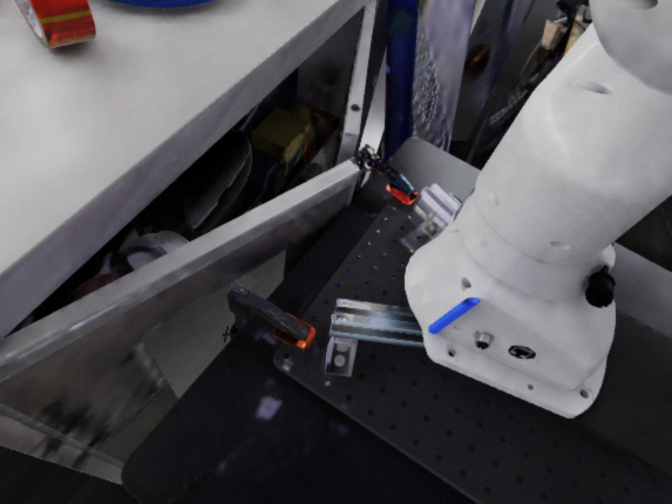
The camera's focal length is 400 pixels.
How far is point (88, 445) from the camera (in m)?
0.53
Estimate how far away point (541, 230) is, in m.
0.27
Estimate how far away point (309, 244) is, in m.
0.57
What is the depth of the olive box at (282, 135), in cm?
90.0
